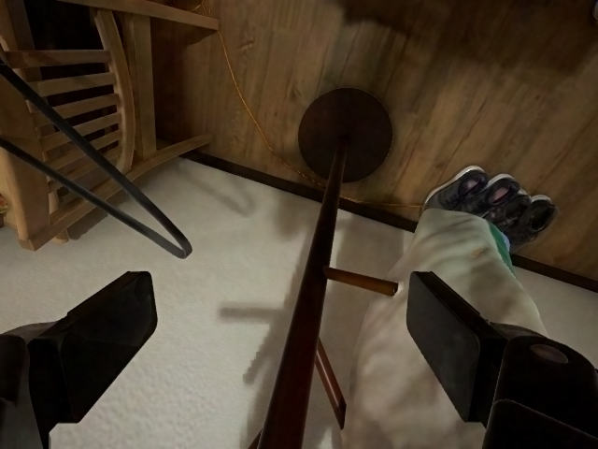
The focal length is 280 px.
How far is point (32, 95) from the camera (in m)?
0.334
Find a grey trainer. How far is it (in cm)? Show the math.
Pixel: (477, 181)
Opposite edges: (449, 181), (464, 202)
Size in pixels = sqrt((464 - 449)^2 + (202 - 181)^2) = 26 px
Real size: about 10.9 cm
Distance = focal length * real size / size in pixels = 280 * 10.9 / 26 = 117.4 cm
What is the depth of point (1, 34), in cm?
46.3
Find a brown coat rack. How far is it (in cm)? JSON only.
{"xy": [336, 154], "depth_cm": 94.7}
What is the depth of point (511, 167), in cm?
111.9
